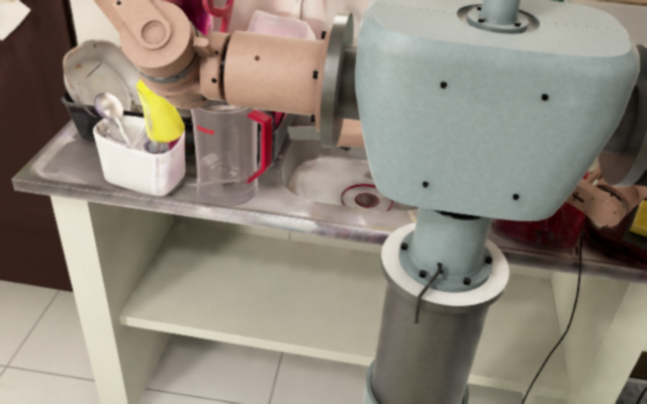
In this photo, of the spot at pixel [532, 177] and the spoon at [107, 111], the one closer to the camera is the spot at pixel [532, 177].
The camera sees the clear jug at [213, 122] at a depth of 1238 millimetres.
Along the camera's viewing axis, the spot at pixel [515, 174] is 725 millimetres out.
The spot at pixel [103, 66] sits 1631 millimetres from the camera.
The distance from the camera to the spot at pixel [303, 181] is 1614 millimetres.
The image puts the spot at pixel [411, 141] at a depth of 724 millimetres.
